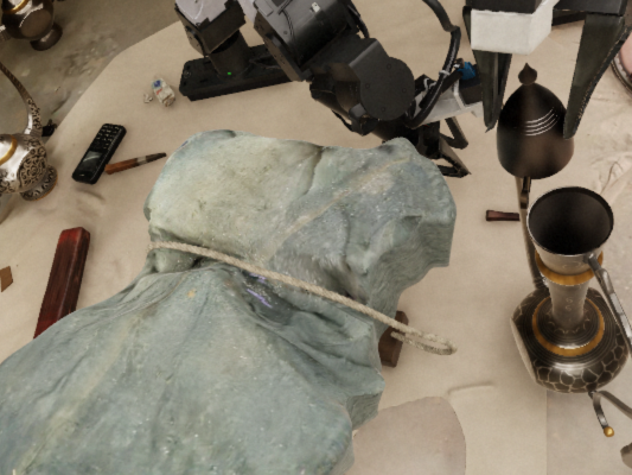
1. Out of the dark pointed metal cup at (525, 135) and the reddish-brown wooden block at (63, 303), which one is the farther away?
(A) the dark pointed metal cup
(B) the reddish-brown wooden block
B
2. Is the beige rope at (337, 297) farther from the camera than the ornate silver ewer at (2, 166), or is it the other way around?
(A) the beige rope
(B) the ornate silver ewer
B
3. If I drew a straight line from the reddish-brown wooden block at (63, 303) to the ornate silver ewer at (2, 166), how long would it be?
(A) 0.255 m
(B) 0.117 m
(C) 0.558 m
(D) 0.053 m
A
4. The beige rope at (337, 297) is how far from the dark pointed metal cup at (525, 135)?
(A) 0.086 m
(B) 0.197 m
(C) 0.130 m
B
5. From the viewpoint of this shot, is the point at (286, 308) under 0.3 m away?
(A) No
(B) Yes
A
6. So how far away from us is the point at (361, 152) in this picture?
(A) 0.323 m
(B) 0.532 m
B
